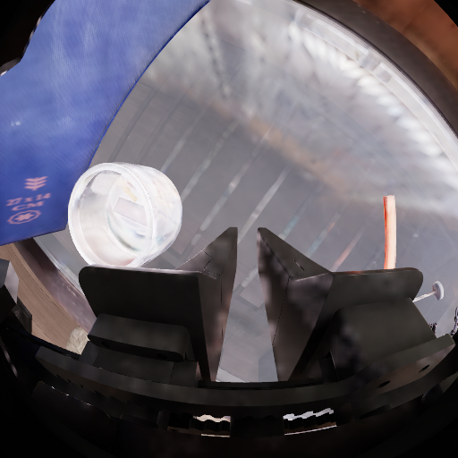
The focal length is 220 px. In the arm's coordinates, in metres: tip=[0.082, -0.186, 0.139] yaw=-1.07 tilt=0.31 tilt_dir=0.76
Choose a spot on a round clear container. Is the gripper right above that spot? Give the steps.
Round clear container: pixel (126, 232)
Spot straight below the gripper: (249, 223)
Gap right in the image ≈ -0.104 m
Gap up in the image ≈ -0.010 m
Image right, in the arm's axes = (cos(yaw), sin(yaw)) = (cos(-1.07), sin(-1.07)) = (0.480, -0.877)
Image up, in the arm's axes = (-sin(yaw), cos(yaw)) = (0.877, 0.480)
Move = gap right · image right + gap up · image up = -0.104 · (0.480, -0.877) + (-0.010) · (0.877, 0.480) = (-0.059, 0.086) m
Target = tip + move = (0.082, -0.186) + (-0.059, 0.086) = (0.023, -0.100) m
Distance to move = √((-0.059)² + 0.086²) = 0.104 m
Lined up (within 0.02 m)? 0.104 ≥ 0.02, so no
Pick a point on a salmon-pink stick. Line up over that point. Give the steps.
Salmon-pink stick: pixel (389, 211)
Spot straight below the gripper: (249, 223)
Gap right in the image ≈ 0.112 m
Gap up in the image ≈ 0.015 m
Image right, in the arm's axes = (cos(yaw), sin(yaw)) = (cos(-1.07), sin(-1.07)) = (0.480, -0.877)
Image up, in the arm's axes = (-sin(yaw), cos(yaw)) = (0.877, 0.480)
Move = gap right · image right + gap up · image up = 0.112 · (0.480, -0.877) + 0.015 · (0.877, 0.480) = (0.067, -0.091) m
Target = tip + move = (0.082, -0.186) + (0.067, -0.091) = (0.149, -0.277) m
Distance to move = √(0.067² + (-0.091)²) = 0.113 m
Already lined up (within 0.02 m)? 0.113 ≥ 0.02, so no
